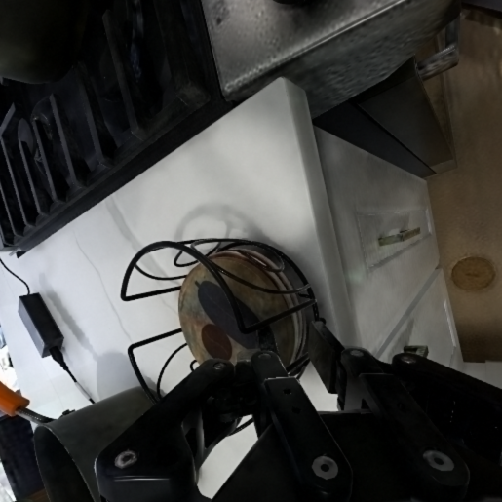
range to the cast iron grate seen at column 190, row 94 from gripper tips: 7.0 inches
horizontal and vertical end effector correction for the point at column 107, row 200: 6.7 inches left / 3.1 inches up
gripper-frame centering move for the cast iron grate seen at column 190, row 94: 2.3 inches left / 5.8 inches up
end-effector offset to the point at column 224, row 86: 1.4 inches left / 6.0 inches up / 3.0 inches forward
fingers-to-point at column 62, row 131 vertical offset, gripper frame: 5.9 inches up
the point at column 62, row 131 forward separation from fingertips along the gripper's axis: 7.8 inches
